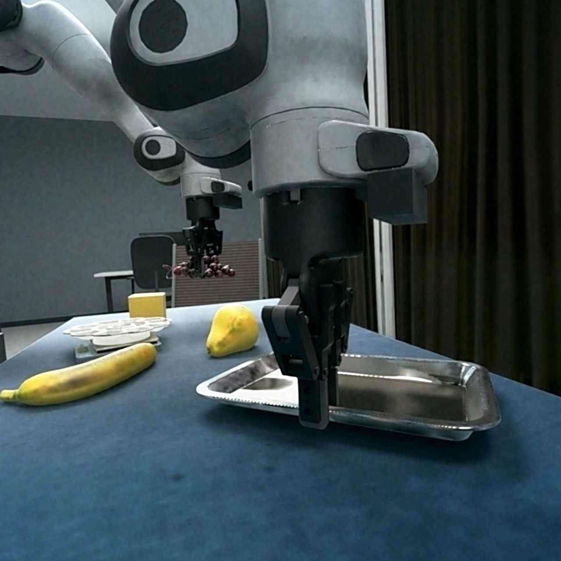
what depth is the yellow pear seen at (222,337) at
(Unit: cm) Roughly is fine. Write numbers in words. fifty-four centimetres
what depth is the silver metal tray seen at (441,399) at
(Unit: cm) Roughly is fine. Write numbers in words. thirty-four centimetres
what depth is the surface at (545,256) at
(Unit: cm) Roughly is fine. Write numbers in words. fifty-three centimetres
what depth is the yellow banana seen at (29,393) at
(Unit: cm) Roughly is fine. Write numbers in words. thirty-nine centimetres
